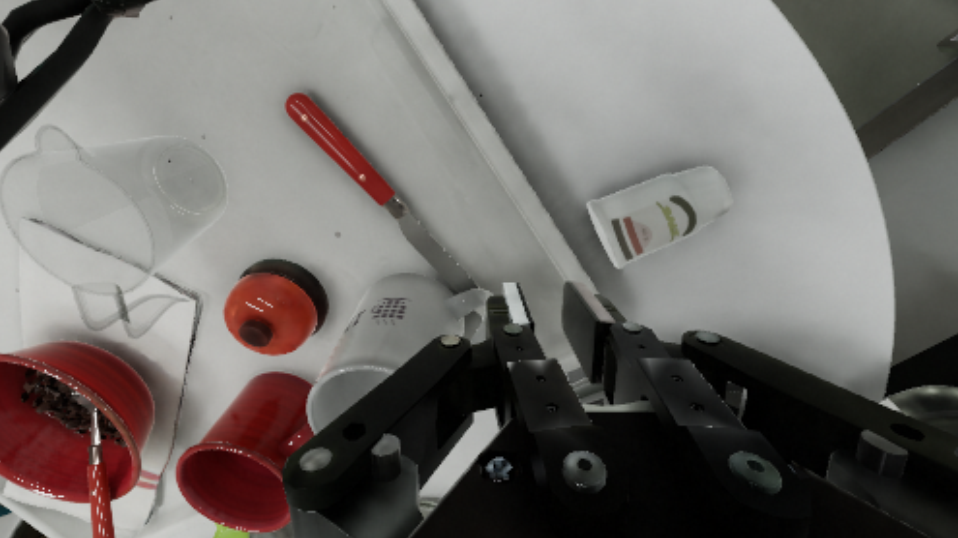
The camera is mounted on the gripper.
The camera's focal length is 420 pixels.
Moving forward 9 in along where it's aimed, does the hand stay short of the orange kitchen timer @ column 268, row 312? No
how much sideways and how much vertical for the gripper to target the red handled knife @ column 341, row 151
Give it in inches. left by 4.2, up by 2.1
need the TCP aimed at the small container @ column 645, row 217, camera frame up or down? up
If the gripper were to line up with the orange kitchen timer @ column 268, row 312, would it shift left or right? left
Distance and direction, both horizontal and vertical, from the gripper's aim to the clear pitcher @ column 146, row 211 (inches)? left by 7.4, up by 1.1
